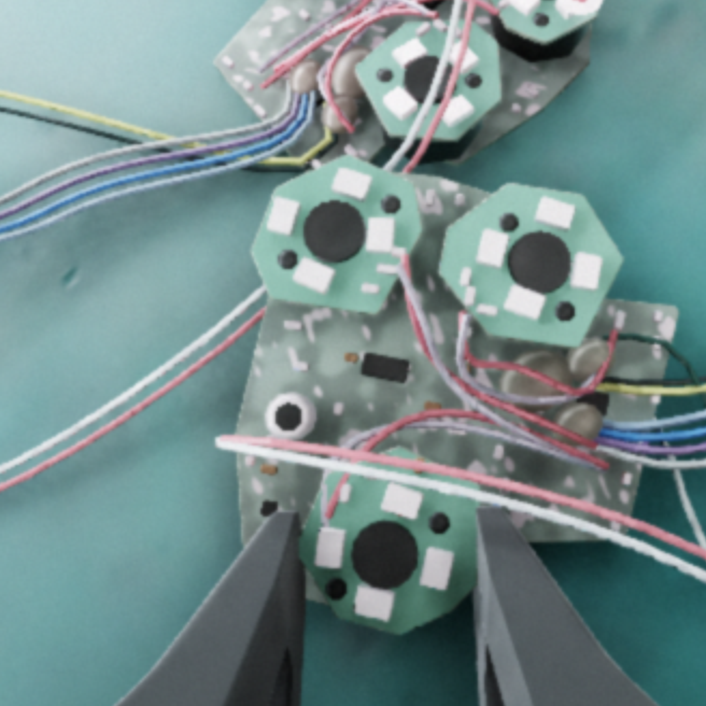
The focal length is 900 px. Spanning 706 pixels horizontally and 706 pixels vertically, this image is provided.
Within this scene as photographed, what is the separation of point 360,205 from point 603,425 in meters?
0.042

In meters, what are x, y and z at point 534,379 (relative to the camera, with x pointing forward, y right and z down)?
(0.113, 0.023, 0.003)

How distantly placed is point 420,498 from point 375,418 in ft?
0.051

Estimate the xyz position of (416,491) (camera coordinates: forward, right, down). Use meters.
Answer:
(0.105, 0.008, 0.016)

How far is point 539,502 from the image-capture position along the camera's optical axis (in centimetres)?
11.5

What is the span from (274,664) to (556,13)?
9.5 cm

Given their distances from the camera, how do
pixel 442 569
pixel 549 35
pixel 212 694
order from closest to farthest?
1. pixel 212 694
2. pixel 442 569
3. pixel 549 35

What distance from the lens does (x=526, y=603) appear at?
83mm

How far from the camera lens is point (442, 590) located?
0.342 ft

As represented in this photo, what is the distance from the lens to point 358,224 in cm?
10.7

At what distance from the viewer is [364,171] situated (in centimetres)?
10.8

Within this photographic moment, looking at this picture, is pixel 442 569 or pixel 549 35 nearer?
pixel 442 569

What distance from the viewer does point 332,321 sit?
118 mm

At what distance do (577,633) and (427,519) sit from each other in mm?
30

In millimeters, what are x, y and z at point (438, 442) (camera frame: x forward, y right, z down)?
(116, 11, 11)

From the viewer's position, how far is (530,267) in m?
0.106

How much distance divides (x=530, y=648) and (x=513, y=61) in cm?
9.3

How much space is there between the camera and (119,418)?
0.123 m

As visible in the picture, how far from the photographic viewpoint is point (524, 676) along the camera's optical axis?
0.238ft

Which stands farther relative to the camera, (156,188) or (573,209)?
(156,188)

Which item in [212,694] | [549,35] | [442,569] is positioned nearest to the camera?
[212,694]

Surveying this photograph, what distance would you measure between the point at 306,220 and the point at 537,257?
1.10 inches
